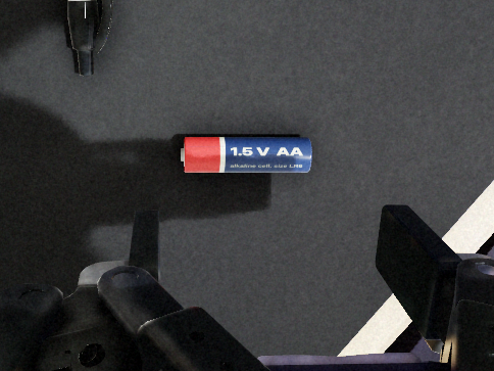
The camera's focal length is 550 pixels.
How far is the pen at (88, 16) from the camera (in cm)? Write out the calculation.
Physical span ≈ 1.6 cm
Opposite edges: (67, 17), (112, 16)
Apparent span = √((112 - 67)² + (17 - 16)²) = 45 px
Depth = focal length · physical span / apparent span = 550 · 1.6 / 45 = 19.6 cm
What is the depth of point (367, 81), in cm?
21.6
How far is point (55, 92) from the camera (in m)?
0.217
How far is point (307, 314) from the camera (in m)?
0.256
